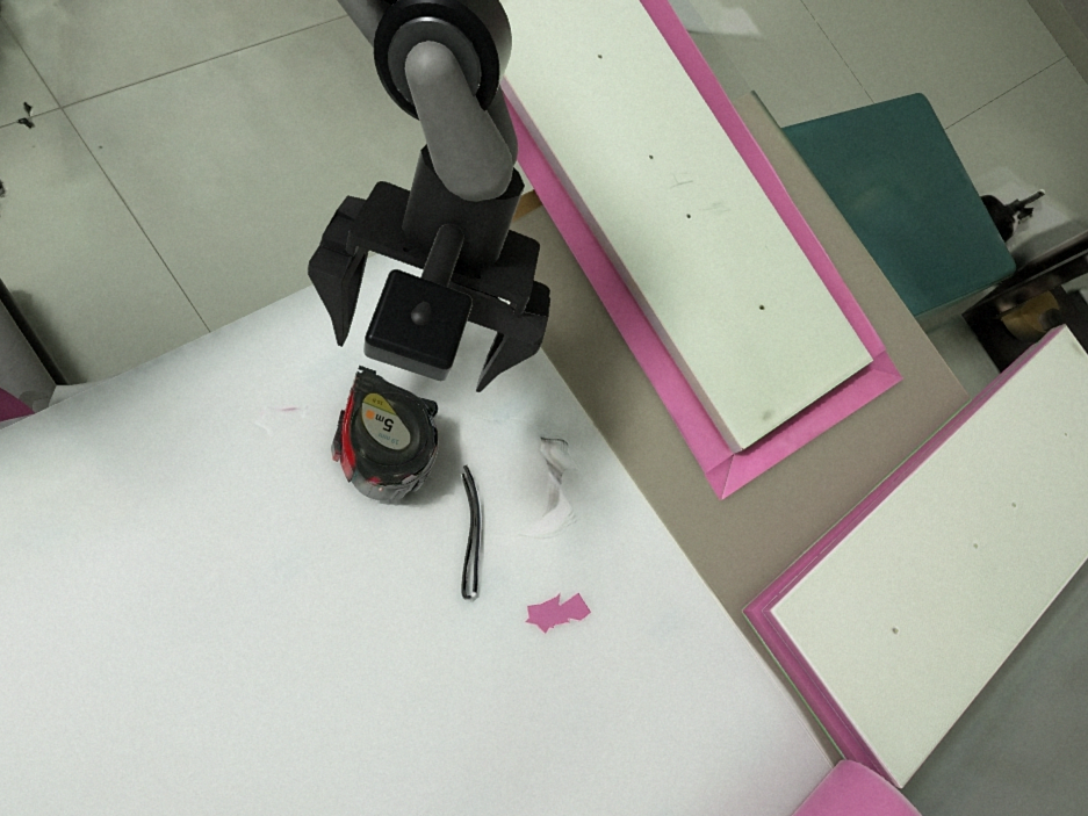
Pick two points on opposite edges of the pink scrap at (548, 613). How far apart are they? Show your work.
True size: about 4.7 cm
Edge pixels: (525, 622), (583, 601)
Apparent size = sqrt((583 - 525)^2 + (622 - 601)^2) = 62 px
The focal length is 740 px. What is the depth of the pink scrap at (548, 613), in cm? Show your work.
Depth = focal length * true size / apparent size = 740 * 4.7 / 62 = 56.1 cm
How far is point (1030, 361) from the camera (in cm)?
72.7
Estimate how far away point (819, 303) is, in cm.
68.4
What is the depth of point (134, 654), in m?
0.465
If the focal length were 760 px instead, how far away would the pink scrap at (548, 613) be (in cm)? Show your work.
Depth = focal length * true size / apparent size = 760 * 4.7 / 62 = 57.6 cm
